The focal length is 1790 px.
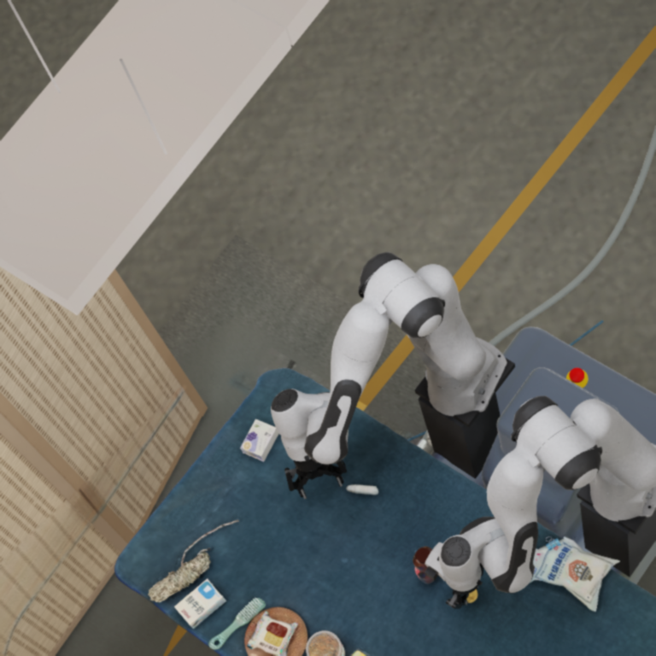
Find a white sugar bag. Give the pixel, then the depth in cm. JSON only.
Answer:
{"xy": [582, 574], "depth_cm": 429.5}

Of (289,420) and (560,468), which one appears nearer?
(560,468)

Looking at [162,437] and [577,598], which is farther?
[162,437]

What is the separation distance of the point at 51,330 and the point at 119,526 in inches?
39.20

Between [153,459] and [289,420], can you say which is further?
[153,459]

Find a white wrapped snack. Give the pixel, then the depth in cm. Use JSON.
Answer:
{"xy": [266, 629], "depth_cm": 437.6}

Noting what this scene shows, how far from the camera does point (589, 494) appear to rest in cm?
440.1

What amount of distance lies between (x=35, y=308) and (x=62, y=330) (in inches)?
7.14

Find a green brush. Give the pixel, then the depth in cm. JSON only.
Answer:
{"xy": [242, 615], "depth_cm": 443.0}

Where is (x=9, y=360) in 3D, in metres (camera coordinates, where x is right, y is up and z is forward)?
(-0.752, -0.078, 4.232)

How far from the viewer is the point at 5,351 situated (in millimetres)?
4197

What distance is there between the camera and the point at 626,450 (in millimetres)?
3964

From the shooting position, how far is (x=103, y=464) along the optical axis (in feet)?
16.203

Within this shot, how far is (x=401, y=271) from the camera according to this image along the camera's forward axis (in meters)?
3.965

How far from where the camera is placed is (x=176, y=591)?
4.468 metres

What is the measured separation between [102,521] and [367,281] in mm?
1458

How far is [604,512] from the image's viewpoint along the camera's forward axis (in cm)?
436.0

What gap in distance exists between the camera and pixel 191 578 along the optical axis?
175.78 inches

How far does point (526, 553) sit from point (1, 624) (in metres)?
1.598

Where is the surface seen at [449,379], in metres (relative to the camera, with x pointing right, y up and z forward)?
(0.298, -0.126, 4.384)
